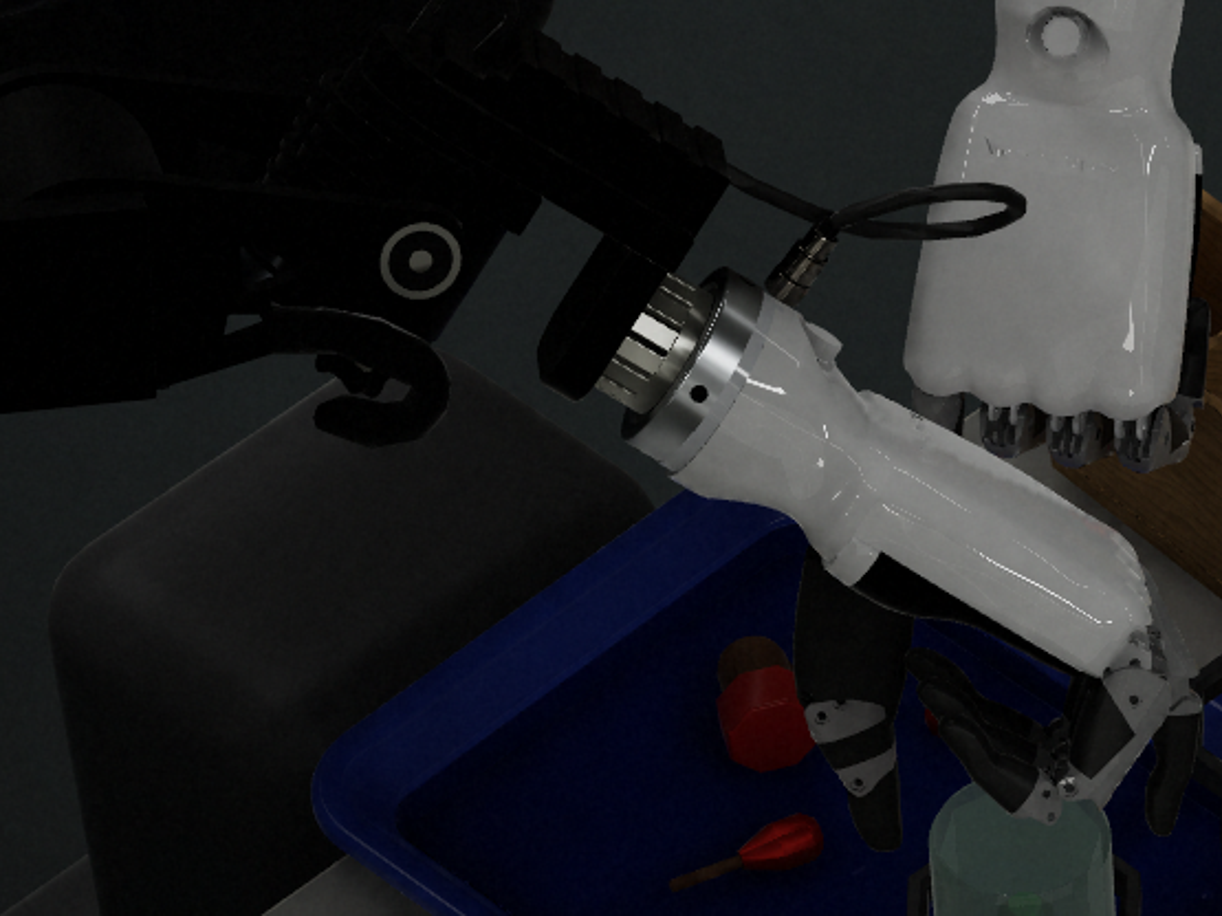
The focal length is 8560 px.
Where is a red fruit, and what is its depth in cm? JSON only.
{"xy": [776, 851], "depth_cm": 260.7}
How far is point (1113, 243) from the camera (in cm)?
249.4
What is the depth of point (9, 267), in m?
2.154
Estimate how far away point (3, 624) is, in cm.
376.4
